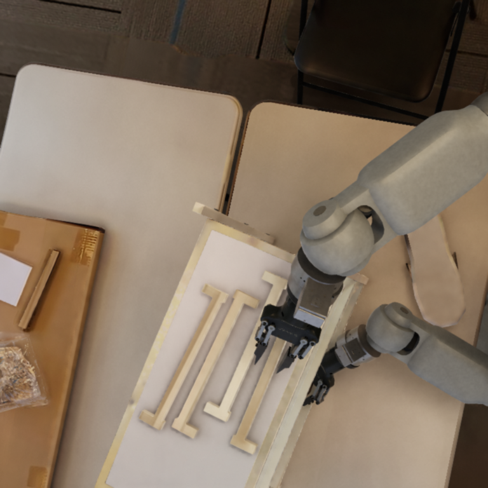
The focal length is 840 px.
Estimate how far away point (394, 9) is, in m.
2.281
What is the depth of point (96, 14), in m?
2.948
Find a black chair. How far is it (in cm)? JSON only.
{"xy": [408, 48], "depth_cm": 226.5}
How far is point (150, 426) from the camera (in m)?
1.421
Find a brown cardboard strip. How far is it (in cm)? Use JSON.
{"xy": [37, 296], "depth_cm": 202.1}
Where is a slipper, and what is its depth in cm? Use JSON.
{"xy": [441, 279], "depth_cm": 183.2}
